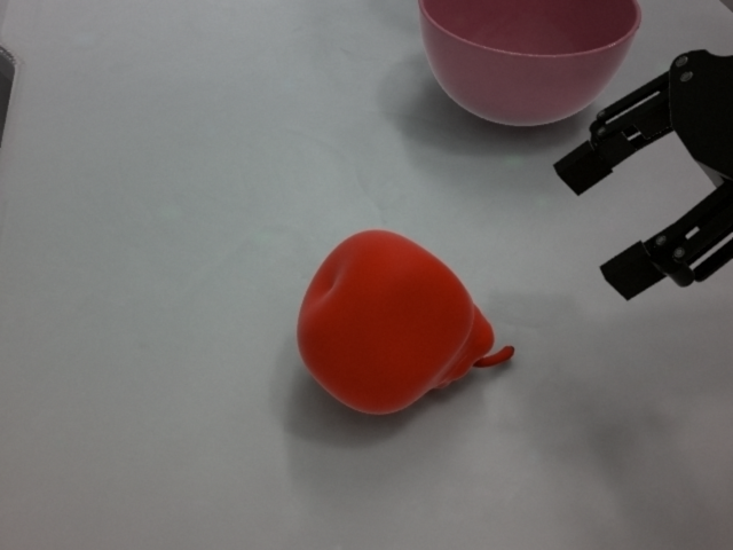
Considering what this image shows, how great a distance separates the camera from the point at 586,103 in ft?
1.826

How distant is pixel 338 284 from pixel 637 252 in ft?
0.407

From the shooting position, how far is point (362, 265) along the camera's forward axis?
364 millimetres

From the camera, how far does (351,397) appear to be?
0.373 metres

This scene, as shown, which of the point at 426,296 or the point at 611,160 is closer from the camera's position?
the point at 426,296

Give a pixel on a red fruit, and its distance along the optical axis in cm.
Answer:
[420,338], 36.3 cm

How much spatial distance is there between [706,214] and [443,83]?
27.6 cm

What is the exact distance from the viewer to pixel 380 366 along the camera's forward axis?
14.20 inches

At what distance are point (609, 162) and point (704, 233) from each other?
0.080 m

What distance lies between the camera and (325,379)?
37.3cm

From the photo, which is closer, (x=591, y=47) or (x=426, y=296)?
(x=426, y=296)

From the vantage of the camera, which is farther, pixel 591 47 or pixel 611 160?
pixel 591 47

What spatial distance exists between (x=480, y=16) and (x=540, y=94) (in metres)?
0.127

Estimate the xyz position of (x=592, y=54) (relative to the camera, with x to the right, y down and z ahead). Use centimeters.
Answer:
(13.5, -13.2, 51.2)

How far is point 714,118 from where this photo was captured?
0.336m

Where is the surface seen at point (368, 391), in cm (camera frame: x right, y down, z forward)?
(0.1, 5.0, 36.8)

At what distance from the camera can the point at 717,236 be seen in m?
0.314

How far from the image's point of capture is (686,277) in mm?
323
